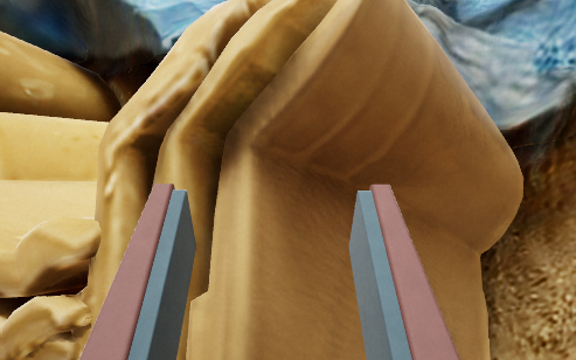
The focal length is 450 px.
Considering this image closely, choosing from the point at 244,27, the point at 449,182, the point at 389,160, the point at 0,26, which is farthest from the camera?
the point at 0,26

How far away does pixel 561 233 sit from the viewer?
14.69 inches

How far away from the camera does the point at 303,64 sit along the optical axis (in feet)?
0.413

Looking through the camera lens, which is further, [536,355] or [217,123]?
[536,355]

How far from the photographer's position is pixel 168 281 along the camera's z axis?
83 millimetres

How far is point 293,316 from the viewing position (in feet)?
0.460

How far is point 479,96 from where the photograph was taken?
36.8 cm

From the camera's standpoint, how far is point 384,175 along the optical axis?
19.9 cm

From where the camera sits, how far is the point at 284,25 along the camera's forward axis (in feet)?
0.401

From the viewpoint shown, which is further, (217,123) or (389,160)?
(389,160)

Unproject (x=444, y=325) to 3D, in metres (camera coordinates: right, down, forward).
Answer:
(0.025, 0.024, 0.074)

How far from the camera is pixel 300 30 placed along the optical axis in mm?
128

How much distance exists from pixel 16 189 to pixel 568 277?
392mm

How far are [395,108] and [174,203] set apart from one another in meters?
0.099

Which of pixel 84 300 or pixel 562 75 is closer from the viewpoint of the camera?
pixel 84 300

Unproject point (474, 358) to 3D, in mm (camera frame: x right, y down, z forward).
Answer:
(131, 125, 322)

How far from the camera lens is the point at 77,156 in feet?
1.019

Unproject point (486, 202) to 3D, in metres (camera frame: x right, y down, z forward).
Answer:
(0.132, 0.015, 0.306)

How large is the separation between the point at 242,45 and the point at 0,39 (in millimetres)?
407

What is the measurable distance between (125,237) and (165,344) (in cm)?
6.5

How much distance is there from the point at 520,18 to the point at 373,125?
26.7cm

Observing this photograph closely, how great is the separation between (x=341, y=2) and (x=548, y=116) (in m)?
0.273

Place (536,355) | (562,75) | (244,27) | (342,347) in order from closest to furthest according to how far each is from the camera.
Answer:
(244,27)
(342,347)
(562,75)
(536,355)
